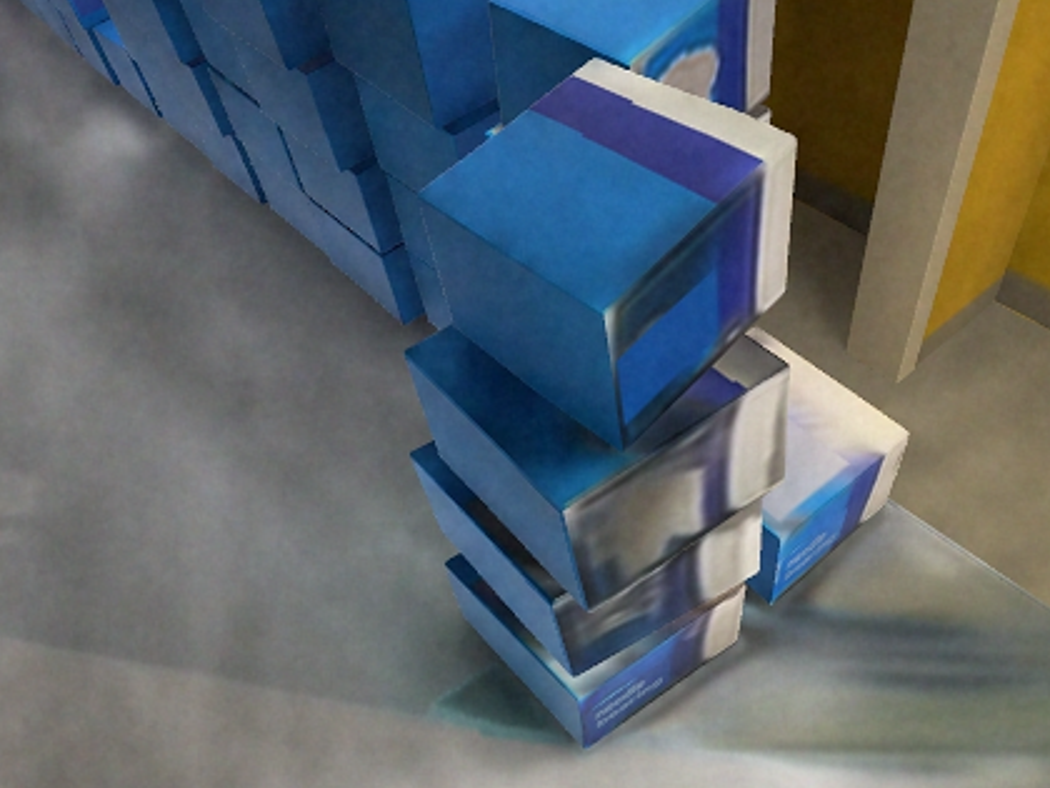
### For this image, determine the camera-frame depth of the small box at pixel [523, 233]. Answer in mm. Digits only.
114

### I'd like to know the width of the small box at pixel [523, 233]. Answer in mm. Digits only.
48

